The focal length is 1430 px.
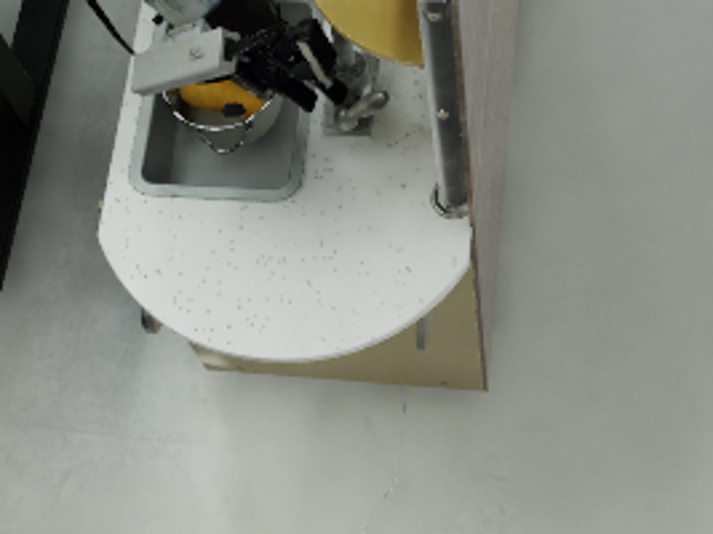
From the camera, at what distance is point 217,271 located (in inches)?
56.98

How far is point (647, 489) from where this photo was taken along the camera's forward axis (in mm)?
1886

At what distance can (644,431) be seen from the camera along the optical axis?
6.284 ft

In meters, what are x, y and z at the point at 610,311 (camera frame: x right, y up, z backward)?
(0.350, -0.061, -1.983)

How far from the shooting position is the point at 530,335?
1.983 metres

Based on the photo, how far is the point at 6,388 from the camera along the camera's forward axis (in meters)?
2.035

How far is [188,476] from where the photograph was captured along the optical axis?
1958 mm

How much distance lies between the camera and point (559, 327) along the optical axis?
1.982 meters

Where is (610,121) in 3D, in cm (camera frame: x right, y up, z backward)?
(36.9, 21.2, -209.2)

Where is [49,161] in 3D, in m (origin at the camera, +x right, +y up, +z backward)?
(-0.468, 0.161, -2.168)

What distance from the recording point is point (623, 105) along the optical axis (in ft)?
6.889

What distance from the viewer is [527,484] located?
1.905m

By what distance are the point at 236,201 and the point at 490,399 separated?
62.0 centimetres
